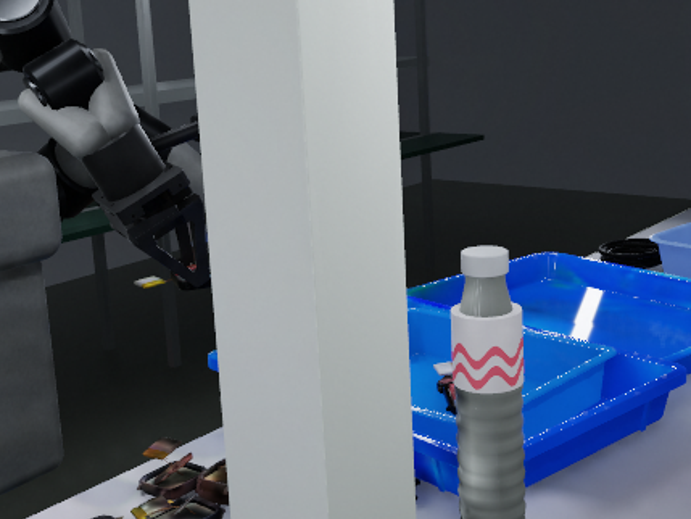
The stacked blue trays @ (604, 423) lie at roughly 0.784 metres from the camera.
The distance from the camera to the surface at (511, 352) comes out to 0.634 metres.
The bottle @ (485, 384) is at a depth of 0.636 metres.
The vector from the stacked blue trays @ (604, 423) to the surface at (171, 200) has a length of 0.395 metres.
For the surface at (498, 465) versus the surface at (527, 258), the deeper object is the surface at (527, 258).
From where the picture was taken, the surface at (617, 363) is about 0.876 metres away.
